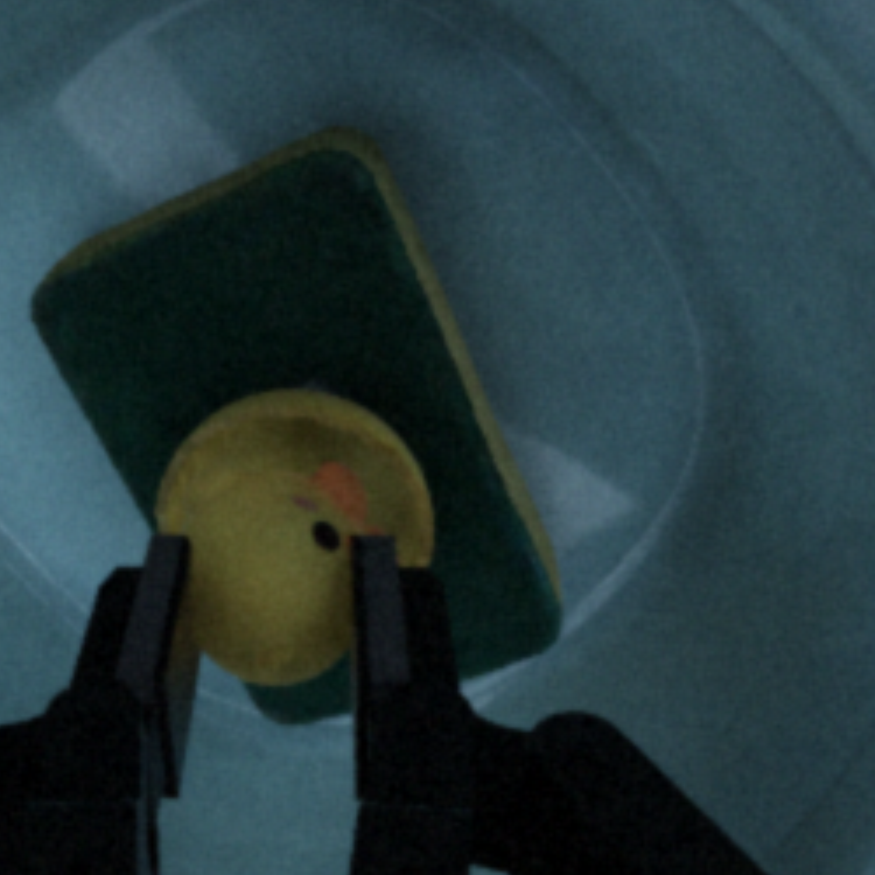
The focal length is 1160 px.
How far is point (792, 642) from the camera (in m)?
0.209
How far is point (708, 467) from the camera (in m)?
0.239
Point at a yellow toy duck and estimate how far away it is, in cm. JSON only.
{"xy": [274, 635], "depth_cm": 16.4}
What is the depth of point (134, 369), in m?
0.207
